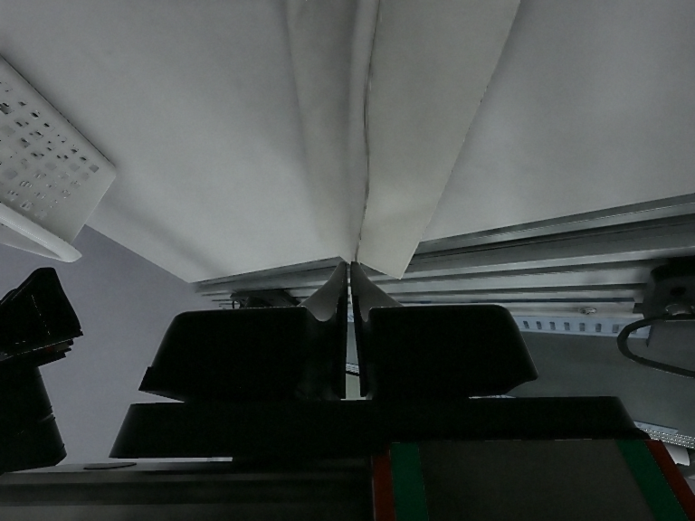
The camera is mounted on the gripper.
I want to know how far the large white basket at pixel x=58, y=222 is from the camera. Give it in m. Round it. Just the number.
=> 0.22
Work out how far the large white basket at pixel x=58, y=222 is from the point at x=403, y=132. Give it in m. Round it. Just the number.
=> 0.32
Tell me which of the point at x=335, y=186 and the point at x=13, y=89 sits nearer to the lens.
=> point at x=335, y=186
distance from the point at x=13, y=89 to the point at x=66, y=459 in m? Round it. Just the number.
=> 0.67
